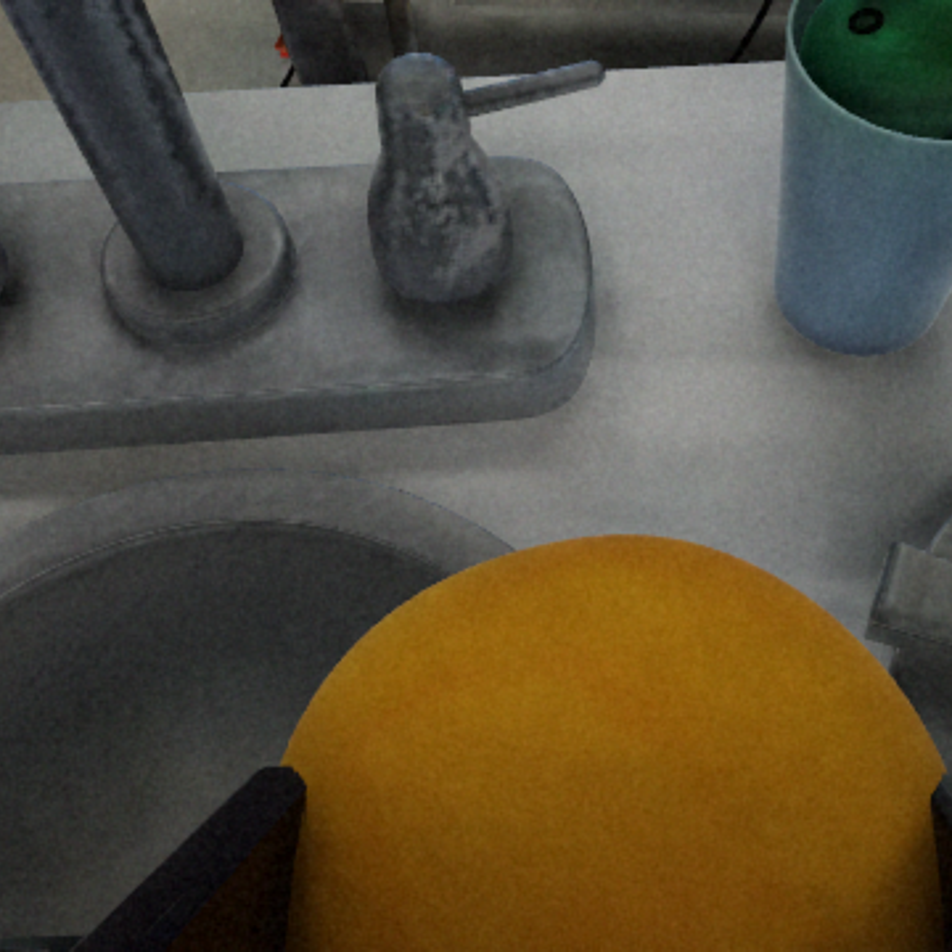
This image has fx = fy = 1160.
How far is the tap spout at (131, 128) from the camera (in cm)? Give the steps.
Actual size ≈ 1.9 cm
Endpoints: (83, 155), (184, 100)
Size in the image = √((184 − 83)² + (155 − 100)²) = 115 px
Distance = focal length × actual size / size in the image = 1160 × 1.9 / 115 = 19.2 cm
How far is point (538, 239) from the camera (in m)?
0.240
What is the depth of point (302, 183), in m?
0.246
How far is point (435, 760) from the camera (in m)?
0.085
